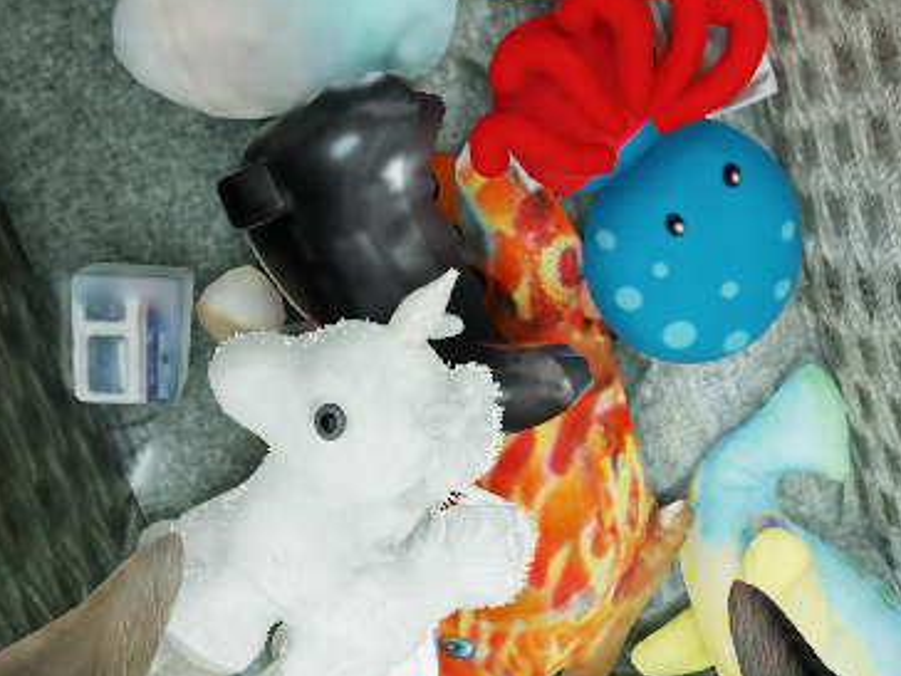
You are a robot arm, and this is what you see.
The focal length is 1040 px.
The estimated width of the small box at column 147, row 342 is 4.4 cm.
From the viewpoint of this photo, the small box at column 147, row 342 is 40.8 cm away.
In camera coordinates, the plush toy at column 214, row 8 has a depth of 37.4 cm.
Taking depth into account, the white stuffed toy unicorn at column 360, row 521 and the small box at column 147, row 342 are 11.1 cm apart.
